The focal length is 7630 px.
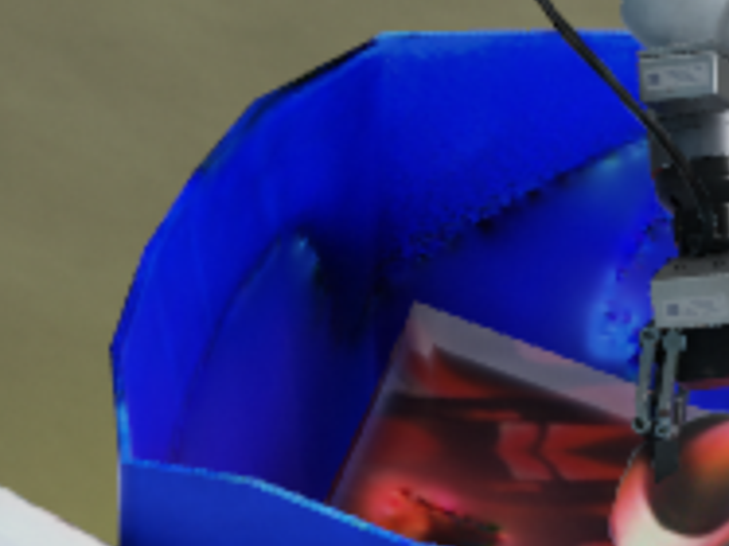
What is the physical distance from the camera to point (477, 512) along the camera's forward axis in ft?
14.57

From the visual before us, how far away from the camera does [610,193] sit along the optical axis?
14.946 ft

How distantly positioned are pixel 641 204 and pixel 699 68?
0.68 metres

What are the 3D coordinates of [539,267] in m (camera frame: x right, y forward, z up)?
(0.105, 4.583, 0.004)

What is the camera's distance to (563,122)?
4531mm

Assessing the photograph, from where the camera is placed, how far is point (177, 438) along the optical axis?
4331mm

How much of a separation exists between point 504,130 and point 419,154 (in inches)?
2.11

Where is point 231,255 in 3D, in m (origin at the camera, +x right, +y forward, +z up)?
(-0.077, 4.408, 0.010)

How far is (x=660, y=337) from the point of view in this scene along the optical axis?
393.5 centimetres

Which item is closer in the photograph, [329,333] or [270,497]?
[270,497]

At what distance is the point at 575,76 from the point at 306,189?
17.5 cm

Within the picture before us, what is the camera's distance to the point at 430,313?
4562 millimetres

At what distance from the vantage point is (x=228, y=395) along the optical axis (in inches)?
173.88

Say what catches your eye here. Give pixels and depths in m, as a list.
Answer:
- printed bag (691, 544): 3.895 m

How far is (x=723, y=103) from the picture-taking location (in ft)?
12.80

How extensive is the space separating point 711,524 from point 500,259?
0.71 metres

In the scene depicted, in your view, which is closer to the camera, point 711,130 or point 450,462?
point 711,130
